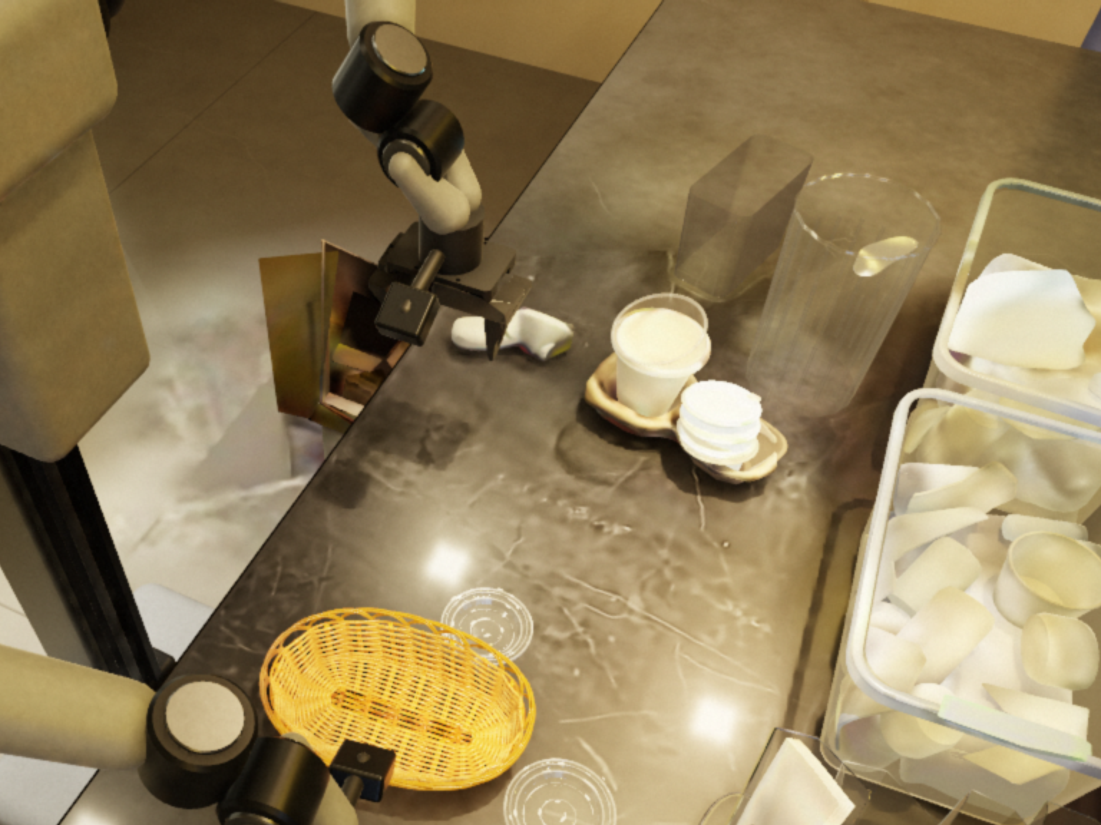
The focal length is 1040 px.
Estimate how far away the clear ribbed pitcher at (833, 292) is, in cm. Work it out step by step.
Actual span: about 13.2 cm
Edges: (777, 262), (893, 324)
Apparent span = sqrt((893 - 777)^2 + (324 - 262)^2) = 132 px
Distance = focal length * actual span / apparent span = 1040 * 13.2 / 132 = 104.0 cm
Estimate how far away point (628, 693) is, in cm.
93.1
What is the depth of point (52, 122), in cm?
76.5
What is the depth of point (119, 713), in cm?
58.3
